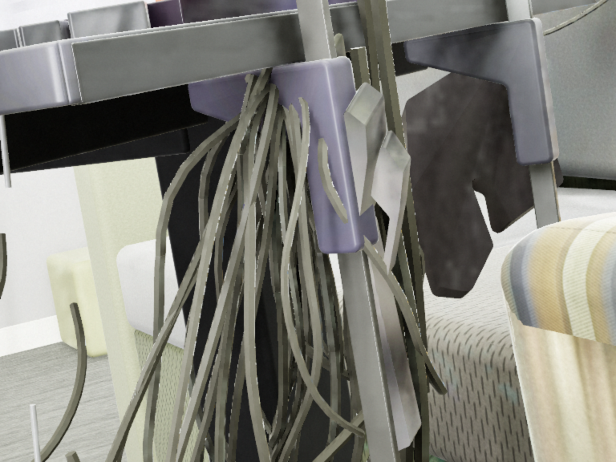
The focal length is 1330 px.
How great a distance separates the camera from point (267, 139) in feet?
1.859

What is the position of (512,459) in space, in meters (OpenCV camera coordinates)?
(0.172, 0.192, 1.117)

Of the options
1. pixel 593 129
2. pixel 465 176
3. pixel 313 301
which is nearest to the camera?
pixel 313 301

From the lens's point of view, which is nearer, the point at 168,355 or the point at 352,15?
the point at 352,15

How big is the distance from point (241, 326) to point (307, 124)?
20.7cm

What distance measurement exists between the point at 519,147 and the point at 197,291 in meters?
0.292

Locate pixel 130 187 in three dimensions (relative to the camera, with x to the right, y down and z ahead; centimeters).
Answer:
(-28.3, -7.0, 212.2)

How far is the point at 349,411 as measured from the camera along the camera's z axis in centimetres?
80.9

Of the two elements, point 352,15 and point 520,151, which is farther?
point 520,151

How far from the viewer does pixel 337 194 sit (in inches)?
22.39

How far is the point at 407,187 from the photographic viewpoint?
1.881 feet

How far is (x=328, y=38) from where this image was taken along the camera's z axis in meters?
0.565

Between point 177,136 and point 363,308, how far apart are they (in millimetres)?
197

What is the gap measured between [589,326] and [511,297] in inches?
2.44

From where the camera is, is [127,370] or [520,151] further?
[127,370]

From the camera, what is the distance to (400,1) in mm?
658

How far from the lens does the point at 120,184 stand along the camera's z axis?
2.115 meters

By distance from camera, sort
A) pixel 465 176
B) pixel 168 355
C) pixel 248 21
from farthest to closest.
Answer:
1. pixel 168 355
2. pixel 465 176
3. pixel 248 21

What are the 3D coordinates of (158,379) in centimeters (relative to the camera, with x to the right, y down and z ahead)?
(-6.7, 6.7, 59.7)

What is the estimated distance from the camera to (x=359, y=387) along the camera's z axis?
59.5cm

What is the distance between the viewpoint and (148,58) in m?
0.485

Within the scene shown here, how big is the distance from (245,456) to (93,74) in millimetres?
356

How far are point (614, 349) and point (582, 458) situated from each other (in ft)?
0.222
